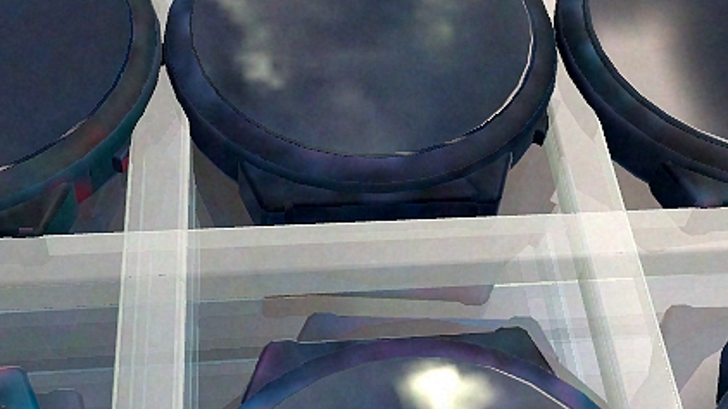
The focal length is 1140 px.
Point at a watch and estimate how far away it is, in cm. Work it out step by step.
Position in the image: (351, 88)
Edge pixels: (165, 68), (557, 58)
Size in the image = sqrt((557 - 165)^2 + (68 - 58)^2) = 392 px
Actual size: about 5.2 cm
Depth = focal length * actual size / size in the image = 1140 * 5.2 / 392 = 15.1 cm
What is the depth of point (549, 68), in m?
0.156
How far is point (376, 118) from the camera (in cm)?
14.4
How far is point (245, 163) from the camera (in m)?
0.141
